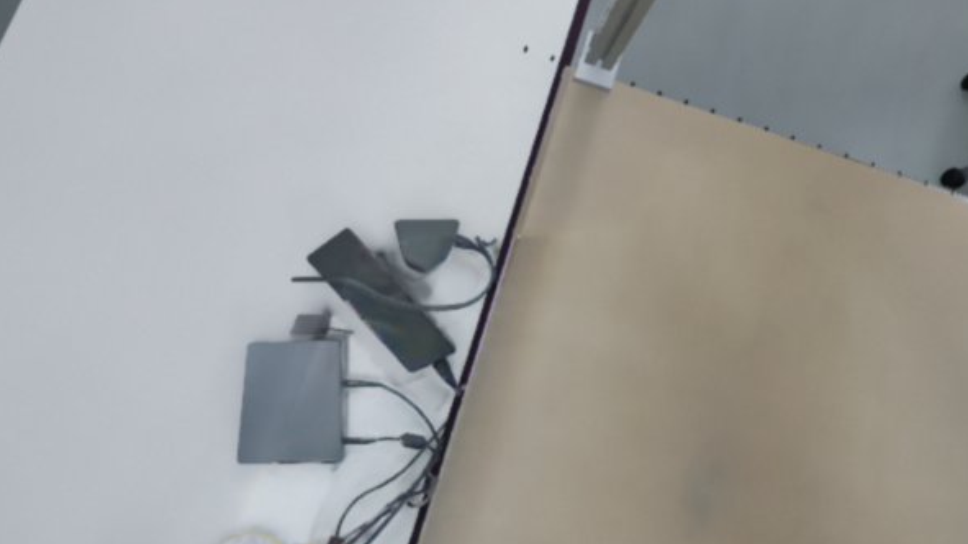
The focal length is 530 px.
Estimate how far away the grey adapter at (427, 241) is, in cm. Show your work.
Real size ≈ 7.1 cm
Edges: (427, 219), (427, 273)
Apparent size = 273 − 219 = 54 px
Distance = focal length × real size ÷ apparent size = 530 × 7.1 ÷ 54 = 69.7 cm
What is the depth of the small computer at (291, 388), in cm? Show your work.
Real size ≈ 14.8 cm
Edges: (291, 340), (291, 463)
Apparent size = 463 − 340 = 123 px
Distance = focal length × real size ÷ apparent size = 530 × 14.8 ÷ 123 = 63.8 cm
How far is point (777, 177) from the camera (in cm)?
75.1
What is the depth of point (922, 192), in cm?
76.0
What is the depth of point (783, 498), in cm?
68.8
